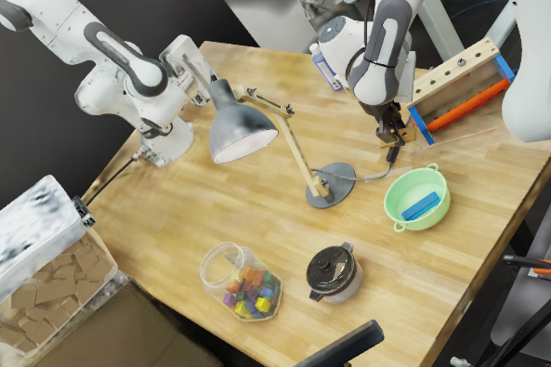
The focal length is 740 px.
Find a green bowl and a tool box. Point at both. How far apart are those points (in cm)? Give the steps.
Green bowl: at (412, 187), depth ~ 179.8 cm
Tool box: at (456, 98), depth ~ 189.0 cm
Difference in the image plane ~ 26.6 cm
Depth difference = 189.0 - 179.8 = 9.2 cm
Straight-line distance = sqrt(difference in the image plane**2 + depth difference**2) = sqrt(26.6**2 + 9.2**2) = 28.1 cm
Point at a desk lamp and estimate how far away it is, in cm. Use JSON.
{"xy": [229, 134], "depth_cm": 153.6}
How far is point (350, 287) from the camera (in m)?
1.699
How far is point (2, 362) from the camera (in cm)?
220.4
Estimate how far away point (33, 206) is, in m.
2.093
